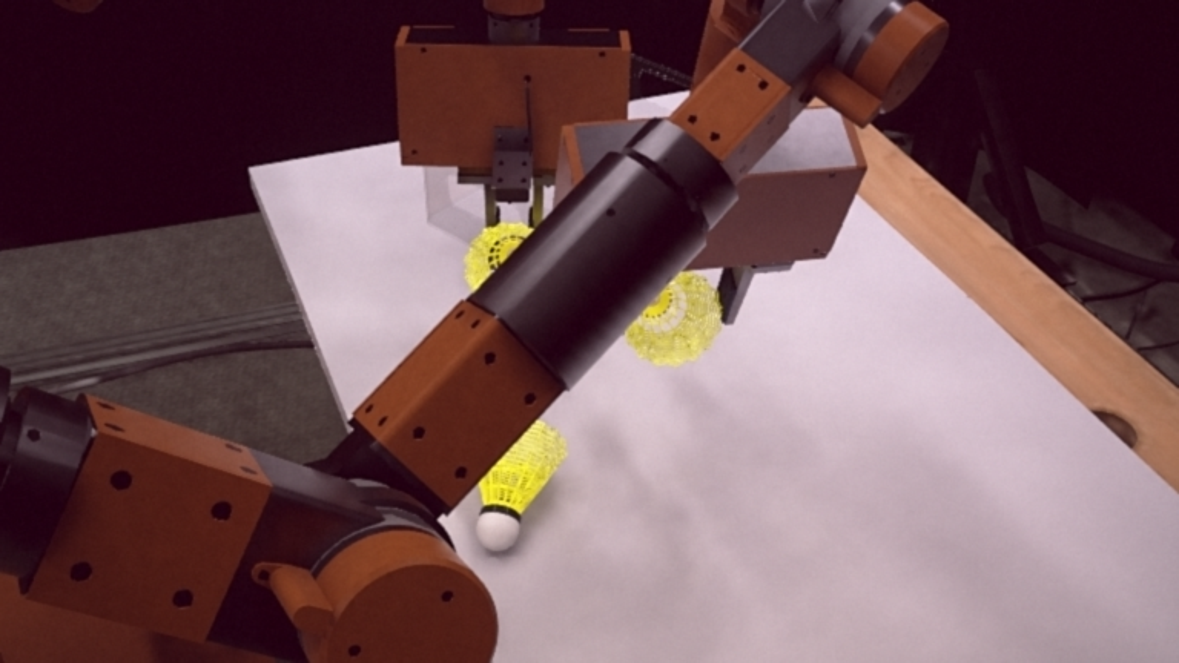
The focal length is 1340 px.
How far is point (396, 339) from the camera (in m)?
1.014
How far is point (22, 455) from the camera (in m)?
0.412
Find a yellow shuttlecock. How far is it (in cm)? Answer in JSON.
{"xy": [662, 300], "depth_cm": 89.4}
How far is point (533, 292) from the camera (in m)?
0.529
